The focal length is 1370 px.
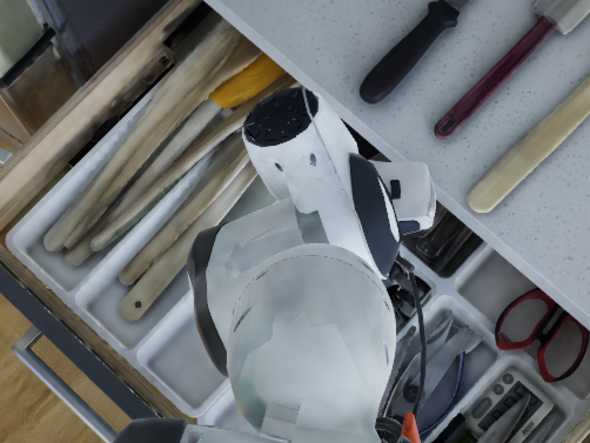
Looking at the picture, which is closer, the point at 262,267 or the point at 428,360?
the point at 262,267

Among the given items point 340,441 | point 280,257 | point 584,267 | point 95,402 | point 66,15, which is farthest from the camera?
point 95,402

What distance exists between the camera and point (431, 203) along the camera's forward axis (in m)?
1.243

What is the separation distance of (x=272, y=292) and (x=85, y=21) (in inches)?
26.30

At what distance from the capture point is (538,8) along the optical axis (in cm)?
135.6

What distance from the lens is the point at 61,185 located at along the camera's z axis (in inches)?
57.73

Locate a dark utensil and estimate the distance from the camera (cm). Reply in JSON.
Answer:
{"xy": [446, 233], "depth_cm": 145.5}

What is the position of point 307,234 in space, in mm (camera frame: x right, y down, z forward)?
(10, 11, 1121)

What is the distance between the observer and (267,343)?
0.810 metres

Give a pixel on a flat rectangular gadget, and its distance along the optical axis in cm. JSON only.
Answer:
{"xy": [537, 408], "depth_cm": 139.7}

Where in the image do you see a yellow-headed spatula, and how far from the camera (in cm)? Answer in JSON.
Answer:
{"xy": [201, 119], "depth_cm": 147.5}

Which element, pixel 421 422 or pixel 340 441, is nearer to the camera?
pixel 340 441

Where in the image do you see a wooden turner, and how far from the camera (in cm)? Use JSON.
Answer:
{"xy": [175, 91], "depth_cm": 148.2}

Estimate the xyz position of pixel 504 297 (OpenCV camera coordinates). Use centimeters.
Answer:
(22.2, 8.1, 144.9)

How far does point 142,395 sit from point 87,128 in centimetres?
31.8

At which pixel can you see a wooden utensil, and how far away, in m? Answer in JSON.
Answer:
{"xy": [223, 162], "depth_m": 1.459}

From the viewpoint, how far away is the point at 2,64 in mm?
1396

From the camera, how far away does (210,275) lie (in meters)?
1.085

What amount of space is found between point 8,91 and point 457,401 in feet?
1.863

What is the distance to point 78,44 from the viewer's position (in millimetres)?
1457

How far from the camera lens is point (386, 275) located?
1.154m

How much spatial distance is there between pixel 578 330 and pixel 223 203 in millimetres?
397
